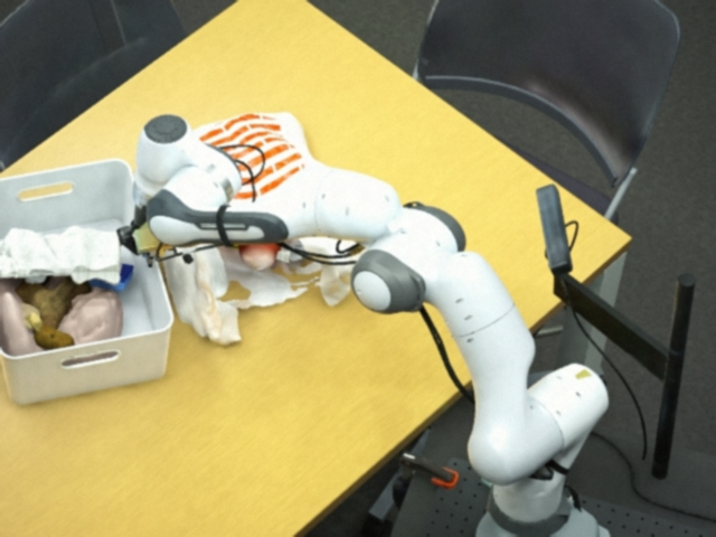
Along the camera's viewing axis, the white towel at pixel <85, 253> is 14.5 feet out.
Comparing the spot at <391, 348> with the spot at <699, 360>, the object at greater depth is the spot at <699, 360>.
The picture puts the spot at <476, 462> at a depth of 13.2 feet.
